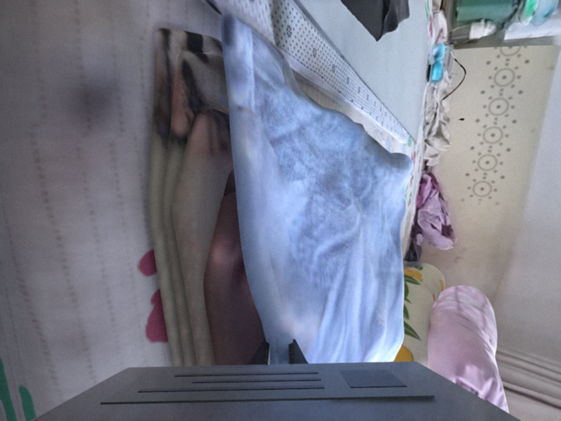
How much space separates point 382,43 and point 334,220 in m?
0.44

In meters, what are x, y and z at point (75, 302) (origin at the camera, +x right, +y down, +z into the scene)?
(-0.106, 0.048, 0.150)

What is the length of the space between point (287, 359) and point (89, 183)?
0.13 metres

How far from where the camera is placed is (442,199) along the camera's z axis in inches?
69.99

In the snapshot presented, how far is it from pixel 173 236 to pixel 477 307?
4.739ft

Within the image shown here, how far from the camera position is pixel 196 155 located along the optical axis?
15.6 cm

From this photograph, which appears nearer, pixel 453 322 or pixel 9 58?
pixel 9 58

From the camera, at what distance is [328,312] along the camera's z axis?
0.622 ft

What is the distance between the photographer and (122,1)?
5.32 inches

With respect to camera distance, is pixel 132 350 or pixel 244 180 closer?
pixel 244 180

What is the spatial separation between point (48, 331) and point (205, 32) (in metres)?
0.19

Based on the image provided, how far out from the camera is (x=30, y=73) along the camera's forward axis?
0.12m

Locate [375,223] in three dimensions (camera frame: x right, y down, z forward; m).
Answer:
(0.095, 0.013, 0.291)

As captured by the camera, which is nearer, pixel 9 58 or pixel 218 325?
pixel 9 58

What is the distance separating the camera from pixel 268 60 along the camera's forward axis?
0.598ft

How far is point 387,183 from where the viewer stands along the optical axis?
32.0 cm

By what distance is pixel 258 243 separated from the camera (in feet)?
0.48
